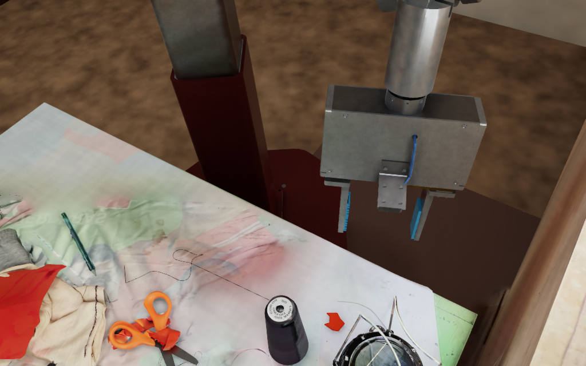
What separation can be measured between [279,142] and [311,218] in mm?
695

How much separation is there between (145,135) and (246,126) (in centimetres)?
119.1

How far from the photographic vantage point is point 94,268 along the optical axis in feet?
2.448

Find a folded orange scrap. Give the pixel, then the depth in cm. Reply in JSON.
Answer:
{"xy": [143, 323], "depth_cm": 68.6}

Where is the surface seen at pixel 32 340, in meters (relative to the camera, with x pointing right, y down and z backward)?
(-0.339, 0.205, -0.659)

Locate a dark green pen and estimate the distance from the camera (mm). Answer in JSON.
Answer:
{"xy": [81, 247], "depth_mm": 768}

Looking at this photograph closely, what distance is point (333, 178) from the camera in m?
0.525

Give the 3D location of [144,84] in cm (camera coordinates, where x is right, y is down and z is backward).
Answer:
(-67.9, -44.8, -231.8)

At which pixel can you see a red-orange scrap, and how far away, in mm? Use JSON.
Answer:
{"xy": [333, 325], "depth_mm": 661}

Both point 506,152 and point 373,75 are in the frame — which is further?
point 373,75

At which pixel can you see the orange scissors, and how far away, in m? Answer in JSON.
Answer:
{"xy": [168, 359], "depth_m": 0.648}

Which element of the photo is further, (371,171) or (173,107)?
(173,107)

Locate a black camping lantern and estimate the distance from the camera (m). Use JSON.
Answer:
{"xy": [365, 350], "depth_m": 0.495}

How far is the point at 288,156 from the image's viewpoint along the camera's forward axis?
59.96 inches

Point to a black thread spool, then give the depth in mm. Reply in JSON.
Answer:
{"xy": [292, 342], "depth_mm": 589}

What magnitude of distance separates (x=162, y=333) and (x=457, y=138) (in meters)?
0.447

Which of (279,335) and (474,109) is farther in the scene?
(279,335)

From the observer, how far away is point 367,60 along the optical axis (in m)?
2.294

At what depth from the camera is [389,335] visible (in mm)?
502

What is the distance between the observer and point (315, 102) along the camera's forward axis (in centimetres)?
214.6

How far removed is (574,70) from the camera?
2.136 meters

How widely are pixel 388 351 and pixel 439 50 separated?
285 millimetres

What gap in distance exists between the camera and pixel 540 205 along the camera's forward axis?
5.639ft
